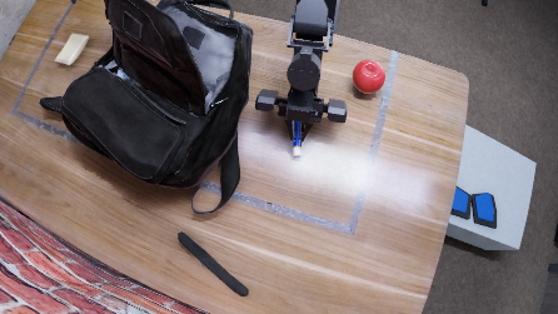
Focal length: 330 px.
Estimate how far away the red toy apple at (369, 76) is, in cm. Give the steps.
Physical size: about 7.4 cm
Edges: (352, 76), (385, 76)
Size in the image = 385 - 352 = 33 px
Depth = focal length * physical size / size in the image = 330 * 7.4 / 33 = 74.0 cm
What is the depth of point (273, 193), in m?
0.712
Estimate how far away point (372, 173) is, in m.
0.699
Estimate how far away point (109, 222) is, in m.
0.731
